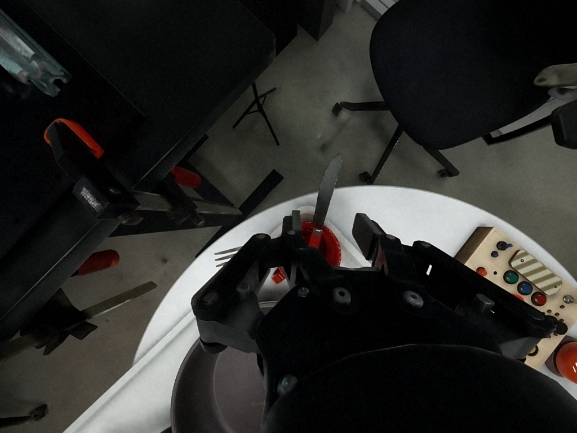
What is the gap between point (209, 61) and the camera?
185 millimetres

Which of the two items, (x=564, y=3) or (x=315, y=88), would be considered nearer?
(x=564, y=3)

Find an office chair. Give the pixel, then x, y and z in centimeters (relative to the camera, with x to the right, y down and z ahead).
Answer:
[467, 92], at (54.5, -37.6, 60.0)

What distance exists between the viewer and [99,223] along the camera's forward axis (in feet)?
0.593

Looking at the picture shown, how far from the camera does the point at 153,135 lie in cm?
18.2

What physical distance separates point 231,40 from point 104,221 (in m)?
0.207

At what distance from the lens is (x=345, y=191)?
0.358 metres

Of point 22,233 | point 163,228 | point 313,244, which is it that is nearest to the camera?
point 22,233

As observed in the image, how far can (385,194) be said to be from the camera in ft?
1.171

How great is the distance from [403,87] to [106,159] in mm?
779

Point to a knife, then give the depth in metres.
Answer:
(320, 218), 0.257 metres

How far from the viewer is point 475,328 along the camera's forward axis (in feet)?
0.232

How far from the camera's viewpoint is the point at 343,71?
43.29 inches

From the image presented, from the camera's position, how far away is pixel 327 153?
1.090 meters

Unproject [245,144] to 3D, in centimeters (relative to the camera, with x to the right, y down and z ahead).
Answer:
(-24.0, -40.1, 110.0)

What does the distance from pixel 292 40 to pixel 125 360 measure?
2.005 meters

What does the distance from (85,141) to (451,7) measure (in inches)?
39.14

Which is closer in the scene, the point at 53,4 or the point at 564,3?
the point at 53,4

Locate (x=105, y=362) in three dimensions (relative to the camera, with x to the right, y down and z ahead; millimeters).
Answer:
(-1010, 802, 1086)
